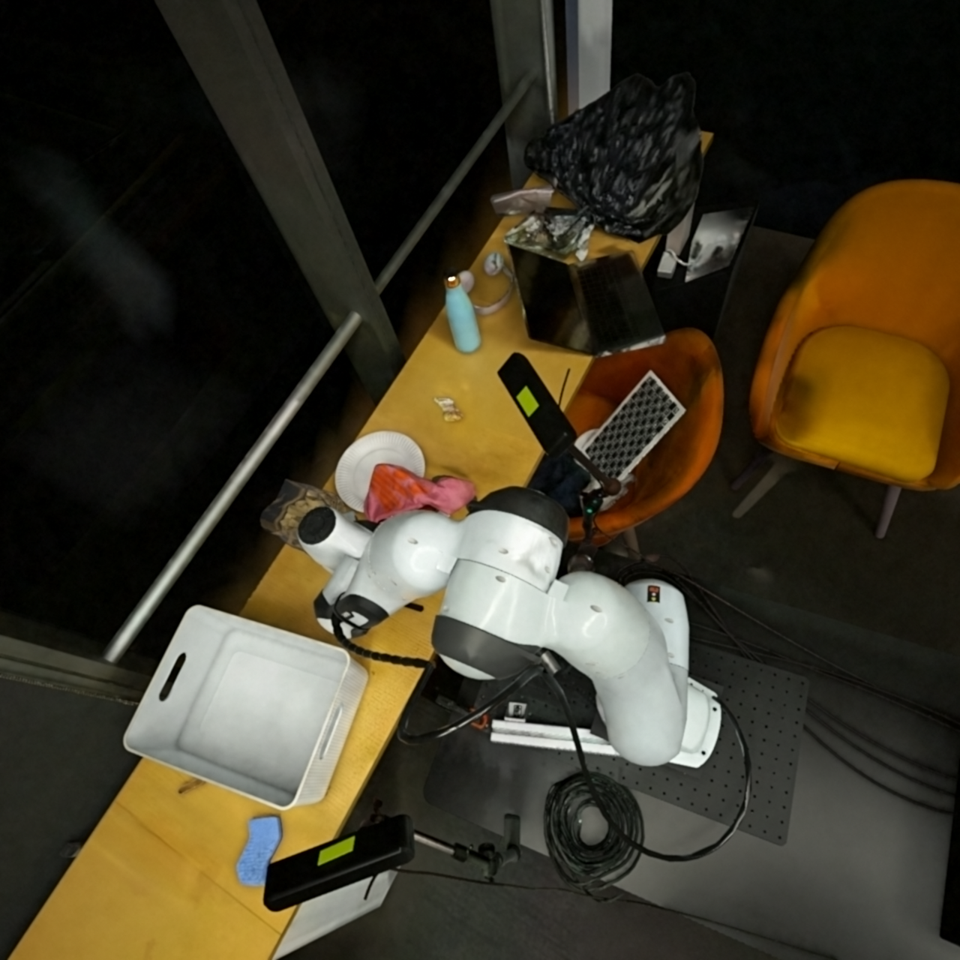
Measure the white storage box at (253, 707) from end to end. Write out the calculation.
Actual size ≈ 40.4 cm
Opposite edges: (156, 669), (344, 742)
Size in the image = √((344 − 156)² + (742 − 669)²) = 202 px
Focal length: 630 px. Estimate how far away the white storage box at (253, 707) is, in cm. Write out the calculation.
Distance = focal length × actual size ÷ size in the image = 630 × 40.4 ÷ 202 = 126.0 cm
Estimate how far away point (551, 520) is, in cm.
69.3
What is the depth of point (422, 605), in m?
1.41
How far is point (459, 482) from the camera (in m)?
1.46
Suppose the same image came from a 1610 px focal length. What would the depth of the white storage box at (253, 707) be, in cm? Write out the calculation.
Distance = focal length × actual size ÷ size in the image = 1610 × 40.4 ÷ 202 = 322.0 cm
